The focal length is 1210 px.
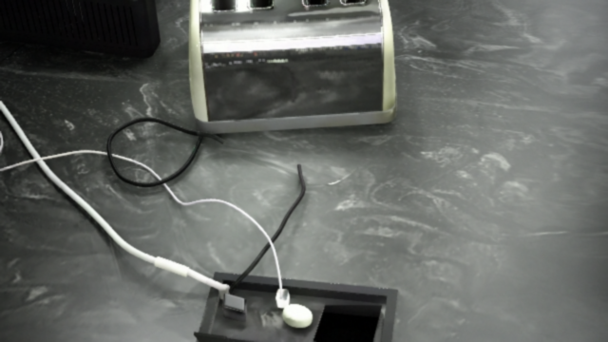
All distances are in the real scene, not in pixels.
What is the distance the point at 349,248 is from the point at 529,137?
0.323 meters

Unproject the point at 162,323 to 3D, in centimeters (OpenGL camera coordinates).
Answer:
(-16.6, -18.0, -143.1)

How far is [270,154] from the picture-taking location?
1.643 m

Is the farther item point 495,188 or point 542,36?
point 542,36

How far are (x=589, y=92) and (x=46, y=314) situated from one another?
81.6 cm

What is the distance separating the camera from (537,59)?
1.782m

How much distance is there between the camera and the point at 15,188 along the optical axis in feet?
5.269

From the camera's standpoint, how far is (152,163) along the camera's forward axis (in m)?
1.635

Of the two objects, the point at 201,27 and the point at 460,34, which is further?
the point at 460,34

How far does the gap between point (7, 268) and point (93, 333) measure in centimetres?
16.1

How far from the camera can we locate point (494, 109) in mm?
1701

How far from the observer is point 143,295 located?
1.463 metres

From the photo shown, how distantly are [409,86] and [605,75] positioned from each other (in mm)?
284

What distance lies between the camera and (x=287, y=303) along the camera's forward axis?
145.1 centimetres

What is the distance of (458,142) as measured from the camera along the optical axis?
1.651 m

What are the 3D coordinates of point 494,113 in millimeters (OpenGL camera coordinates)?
(266, 80, -1695)

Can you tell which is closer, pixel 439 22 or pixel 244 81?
pixel 244 81
